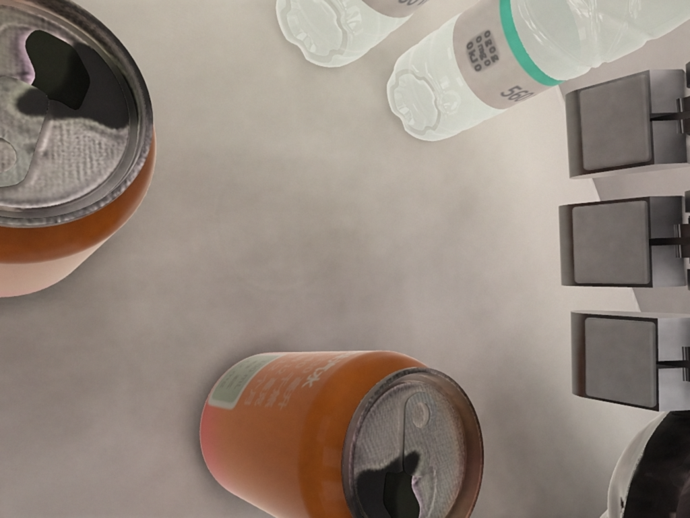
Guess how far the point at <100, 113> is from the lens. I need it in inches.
Roughly 4.8 inches.
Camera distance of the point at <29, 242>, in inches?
Roughly 4.5 inches.
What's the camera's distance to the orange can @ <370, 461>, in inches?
Roughly 5.9 inches.
